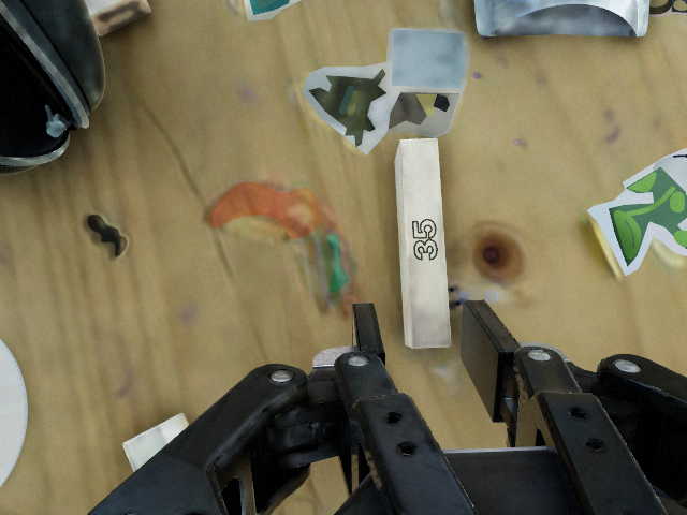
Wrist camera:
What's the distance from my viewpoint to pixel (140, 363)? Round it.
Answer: 20 centimeters.
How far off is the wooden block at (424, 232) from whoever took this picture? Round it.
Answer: 18 centimeters.
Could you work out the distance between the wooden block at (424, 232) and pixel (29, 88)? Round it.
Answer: 17 centimeters.
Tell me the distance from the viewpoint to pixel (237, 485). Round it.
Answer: 10 centimeters.
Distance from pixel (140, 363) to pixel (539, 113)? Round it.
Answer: 19 centimeters.
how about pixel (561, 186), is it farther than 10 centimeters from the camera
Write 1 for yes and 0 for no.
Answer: 1
